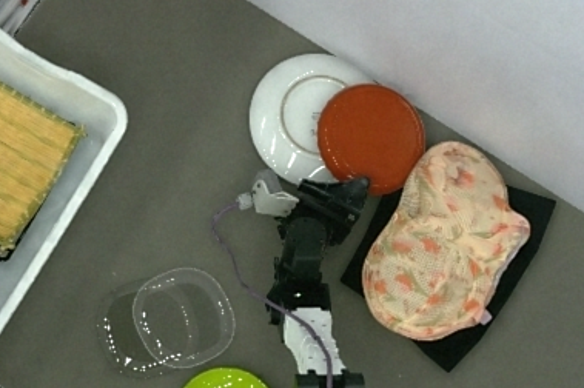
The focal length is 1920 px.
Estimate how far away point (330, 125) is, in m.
2.861
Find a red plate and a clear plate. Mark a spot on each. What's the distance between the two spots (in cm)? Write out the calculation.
Red plate: pixel (382, 148), depth ≈ 288.0 cm
Clear plate: pixel (119, 316), depth ≈ 277.7 cm
Gap across the image ≈ 45.7 cm
Depth gap = 288.0 − 277.7 = 10.3 cm
Total distance = √(gap across the image² + depth gap²) = √(45.7² + 10.3²) = 46.8 cm
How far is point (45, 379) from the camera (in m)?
2.752
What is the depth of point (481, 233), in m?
2.874
